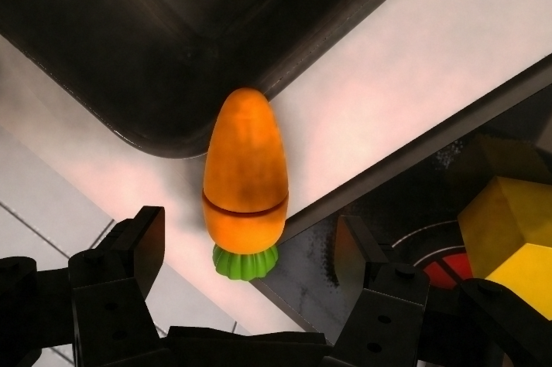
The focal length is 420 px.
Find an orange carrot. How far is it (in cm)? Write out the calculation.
Position in the image: (234, 146)
Endpoints: (246, 87), (246, 212)
Size in the image = 212 − 87 = 125 px
True size ≈ 4.9 cm
Depth = focal length × true size / size in the image = 420 × 4.9 / 125 = 16.5 cm
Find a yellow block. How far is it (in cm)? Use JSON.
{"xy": [535, 229], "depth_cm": 14.4}
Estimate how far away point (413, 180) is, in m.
0.181
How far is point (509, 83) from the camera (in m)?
0.154
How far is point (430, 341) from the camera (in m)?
0.101
